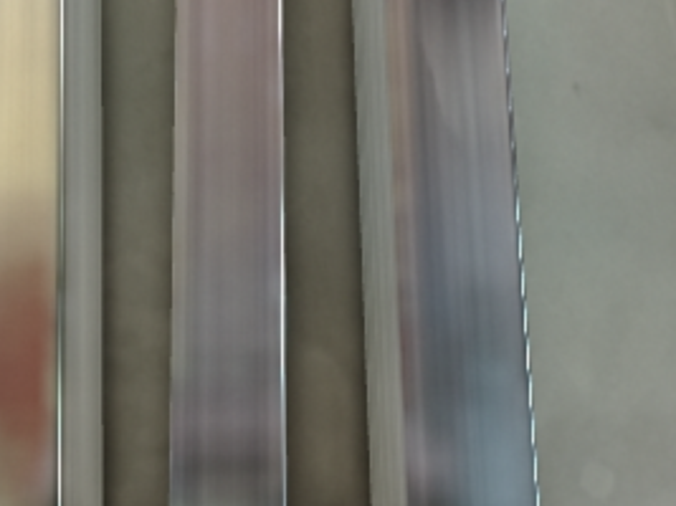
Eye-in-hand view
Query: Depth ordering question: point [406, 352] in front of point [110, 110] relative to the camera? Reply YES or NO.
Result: YES
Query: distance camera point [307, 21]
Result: Close to 239 millimetres.
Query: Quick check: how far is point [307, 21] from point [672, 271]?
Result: Best guess: 225 millimetres.
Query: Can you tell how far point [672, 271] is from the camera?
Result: Looks like 271 millimetres.
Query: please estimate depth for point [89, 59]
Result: Roughly 190 millimetres from the viewpoint.
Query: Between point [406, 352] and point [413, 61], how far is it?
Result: About 117 millimetres apart.
